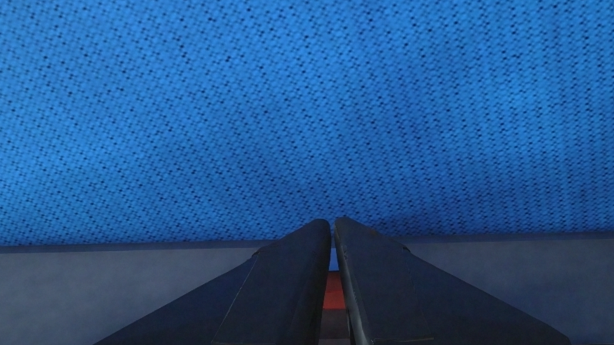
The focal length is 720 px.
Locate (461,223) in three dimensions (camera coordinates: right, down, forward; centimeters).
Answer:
(5.0, 1.7, 23.1)

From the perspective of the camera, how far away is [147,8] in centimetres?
18.1

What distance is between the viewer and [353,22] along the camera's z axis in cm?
18.3

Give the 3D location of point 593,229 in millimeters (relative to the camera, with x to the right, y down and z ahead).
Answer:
(94, 19, 233)

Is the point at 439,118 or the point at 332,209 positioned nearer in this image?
the point at 439,118

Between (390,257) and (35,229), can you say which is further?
(35,229)

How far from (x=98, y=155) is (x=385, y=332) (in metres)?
0.142

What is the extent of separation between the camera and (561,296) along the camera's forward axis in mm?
213

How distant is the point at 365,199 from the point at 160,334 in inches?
5.27

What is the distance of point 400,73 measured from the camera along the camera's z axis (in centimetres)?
19.3

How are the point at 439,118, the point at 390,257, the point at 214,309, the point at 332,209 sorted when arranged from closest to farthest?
1. the point at 214,309
2. the point at 390,257
3. the point at 439,118
4. the point at 332,209

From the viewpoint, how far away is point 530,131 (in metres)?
0.206

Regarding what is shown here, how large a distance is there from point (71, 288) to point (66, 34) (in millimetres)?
81

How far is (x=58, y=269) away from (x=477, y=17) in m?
0.148

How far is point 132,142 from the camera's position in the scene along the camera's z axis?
8.25 inches

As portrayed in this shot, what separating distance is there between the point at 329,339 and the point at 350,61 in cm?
7.6

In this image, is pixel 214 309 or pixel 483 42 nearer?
pixel 214 309

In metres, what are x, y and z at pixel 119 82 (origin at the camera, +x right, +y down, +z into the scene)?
(-0.051, -0.024, 0.196)

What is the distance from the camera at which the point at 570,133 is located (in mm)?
206

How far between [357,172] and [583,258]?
7.8 cm

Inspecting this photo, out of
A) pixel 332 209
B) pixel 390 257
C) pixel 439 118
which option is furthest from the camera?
pixel 332 209

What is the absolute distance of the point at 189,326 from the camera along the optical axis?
9.9 centimetres

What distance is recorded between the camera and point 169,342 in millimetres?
94
